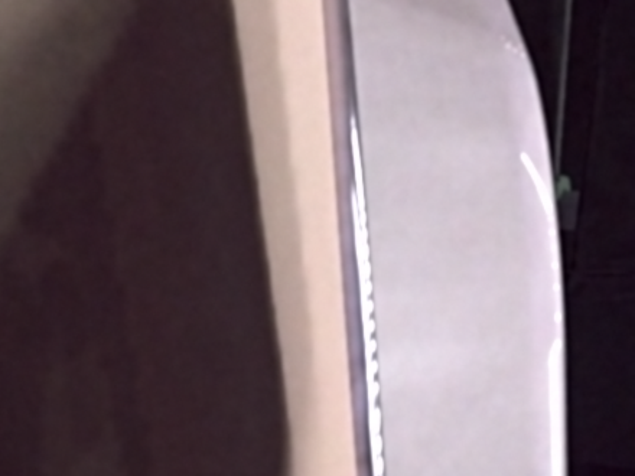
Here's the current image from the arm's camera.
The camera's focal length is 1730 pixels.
the white dish near 435,205 z distance from camera: 146 mm
range to the point at 326,351: 341 mm
range to the point at 244,439: 299 mm
